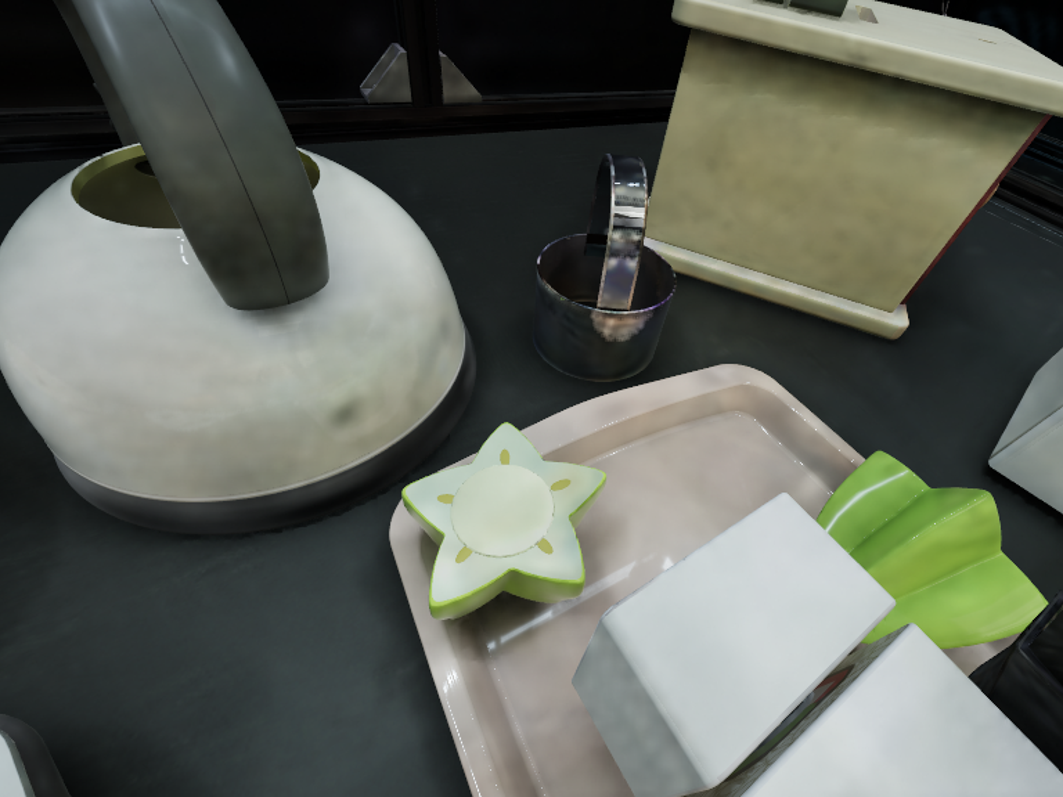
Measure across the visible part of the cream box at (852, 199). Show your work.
Real span ≈ 15.2 cm
Endpoints: (826, 319), (895, 5)
Apparent span = √((895 - 826)² + (319 - 5)²) = 321 px
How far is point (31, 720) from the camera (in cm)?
10.2
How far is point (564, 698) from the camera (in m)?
0.12
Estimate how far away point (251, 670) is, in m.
0.11
